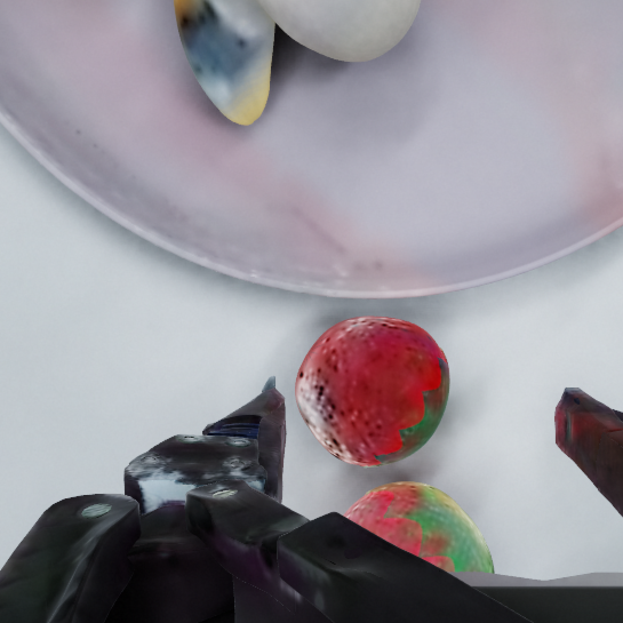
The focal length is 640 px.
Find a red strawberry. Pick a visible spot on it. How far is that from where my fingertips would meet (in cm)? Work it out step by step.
Where the fingertips would meet: at (415, 400), depth ≈ 19.9 cm
Red strawberry: at (360, 364), depth ≈ 18.1 cm
Ahead = object depth - fingertip depth = 18.1 - 19.9 = -1.8 cm
Right of the fingertips ≈ -1.8 cm
Down from the fingertips ≈ -1.2 cm
Distance = √(ahead² + right² + down²) = √((-1.8)² + (-1.8)² + (-1.2)²) = 2.8 cm
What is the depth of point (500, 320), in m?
0.215
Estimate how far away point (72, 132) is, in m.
0.190
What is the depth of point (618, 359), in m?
0.220
